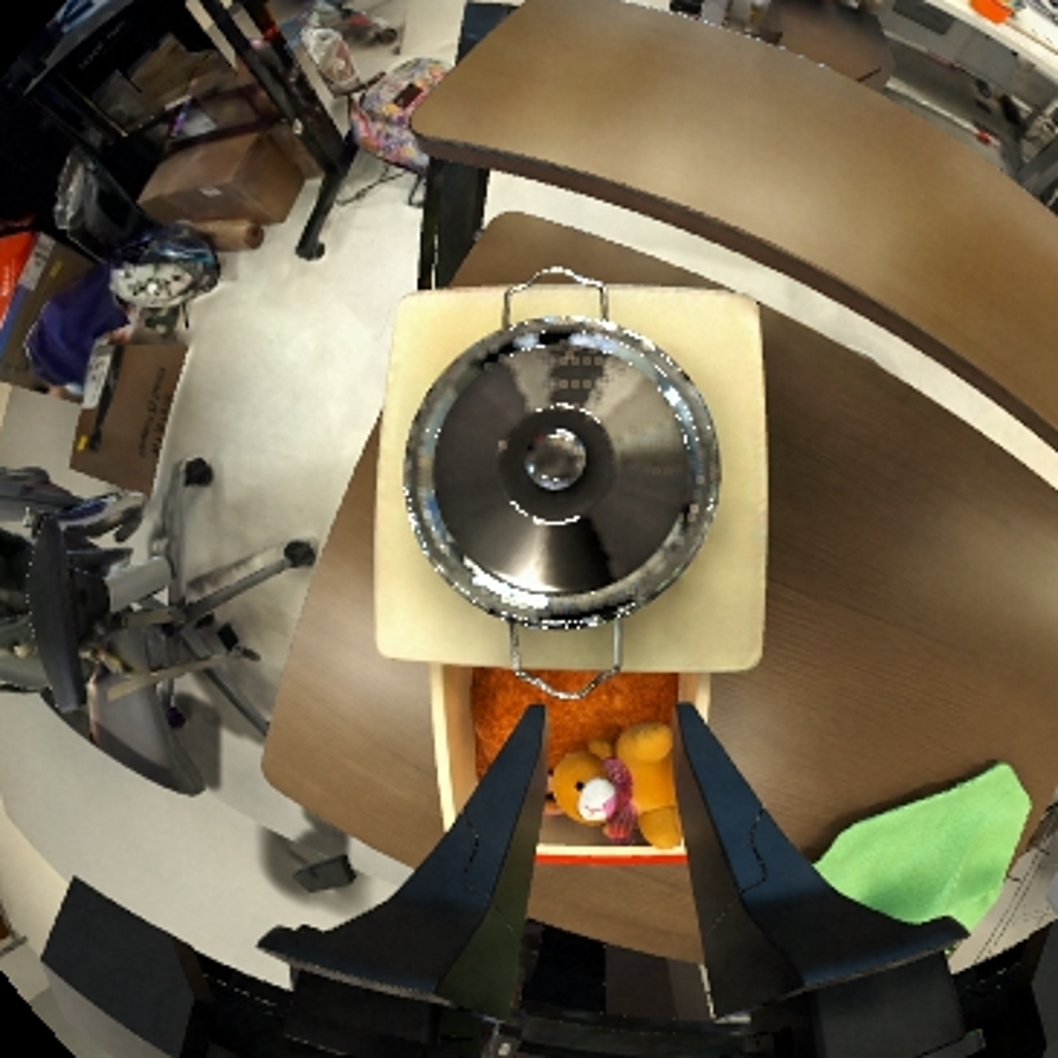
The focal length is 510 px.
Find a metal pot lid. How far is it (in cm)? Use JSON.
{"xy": [572, 415], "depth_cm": 15.5}
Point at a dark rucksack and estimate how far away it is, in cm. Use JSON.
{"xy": [21, 557], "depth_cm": 38.4}
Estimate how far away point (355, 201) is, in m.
1.054
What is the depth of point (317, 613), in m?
0.295
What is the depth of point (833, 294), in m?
0.182
